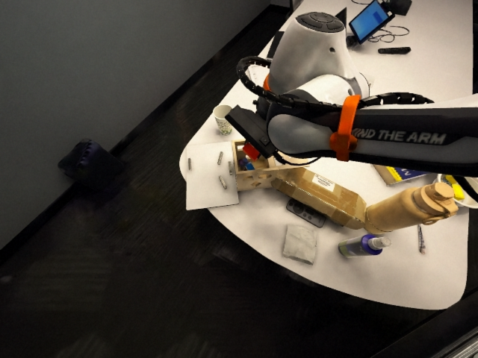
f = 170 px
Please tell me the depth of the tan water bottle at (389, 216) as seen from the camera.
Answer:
0.487 metres
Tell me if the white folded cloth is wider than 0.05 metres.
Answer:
yes
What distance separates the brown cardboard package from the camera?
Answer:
0.594 metres
